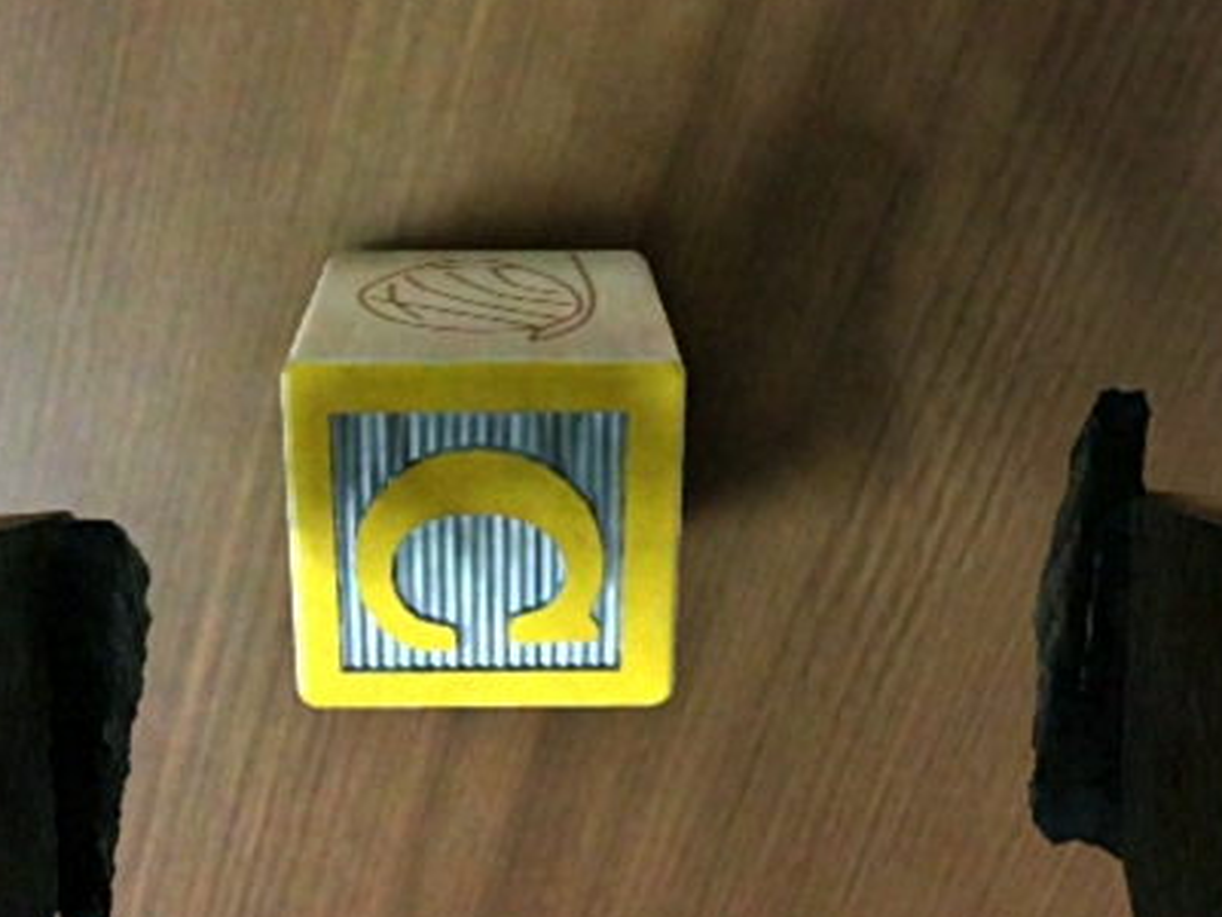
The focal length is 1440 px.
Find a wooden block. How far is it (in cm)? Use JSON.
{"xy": [410, 383], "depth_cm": 10.4}
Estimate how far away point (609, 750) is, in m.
0.149
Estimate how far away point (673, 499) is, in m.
0.108
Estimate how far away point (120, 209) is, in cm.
13.0
